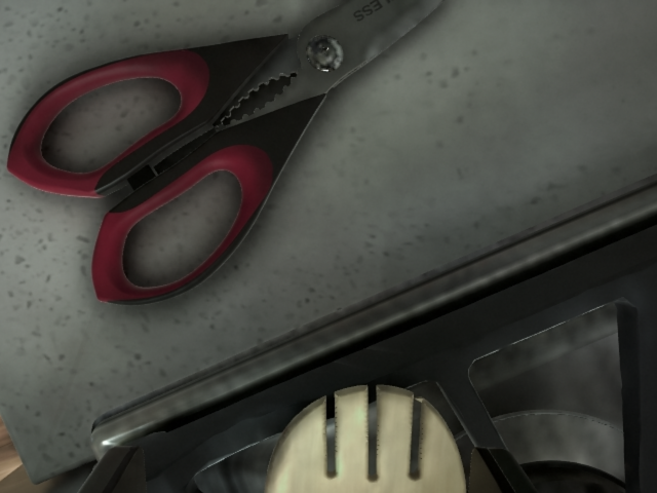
Compute the depth of the red handled scissors located at (x=202, y=76) in camera coordinates.
about 17.5cm
Compute the depth of the point at (x=292, y=432) in camera coordinates.
about 13.5cm
Compute the depth of the point at (x=121, y=437) in camera coordinates.
about 18.1cm
Compute the depth of the wooden slotted spoon located at (x=439, y=449) in camera coordinates.
about 13.7cm
Compute the depth of the point at (x=583, y=11) in camera coordinates.
about 19.4cm
Compute the depth of the point at (x=537, y=58) in camera coordinates.
about 19.4cm
What's the depth of the point at (x=108, y=433) in this frame?
about 18.0cm
Using depth, how far is the wooden slotted spoon located at (x=439, y=449) from the point at (x=583, y=11)?
about 17.9cm
